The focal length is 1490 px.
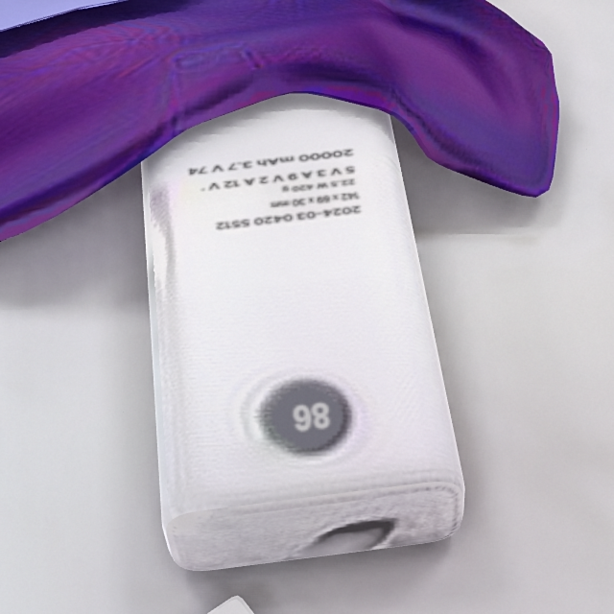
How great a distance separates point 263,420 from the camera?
34.5cm

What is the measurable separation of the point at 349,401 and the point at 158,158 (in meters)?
0.09

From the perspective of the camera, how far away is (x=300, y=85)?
1.328 ft

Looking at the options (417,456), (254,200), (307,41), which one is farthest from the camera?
(307,41)

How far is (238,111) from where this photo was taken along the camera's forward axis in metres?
0.41

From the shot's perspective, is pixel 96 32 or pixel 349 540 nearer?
pixel 349 540

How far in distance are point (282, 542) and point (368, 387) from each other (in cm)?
4.1

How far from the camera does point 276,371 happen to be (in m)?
0.35

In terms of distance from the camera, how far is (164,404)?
352mm

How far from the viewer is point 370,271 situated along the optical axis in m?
0.37

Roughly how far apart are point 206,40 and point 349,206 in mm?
72

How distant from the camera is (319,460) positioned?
13.30 inches

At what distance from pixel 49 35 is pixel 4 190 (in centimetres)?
6.1

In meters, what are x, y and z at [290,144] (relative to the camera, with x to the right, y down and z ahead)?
(-0.004, -0.043, 0.398)

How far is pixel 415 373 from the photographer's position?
35.1cm

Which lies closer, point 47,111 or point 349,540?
point 349,540

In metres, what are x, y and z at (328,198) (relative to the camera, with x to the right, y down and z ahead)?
(0.006, -0.028, 0.385)
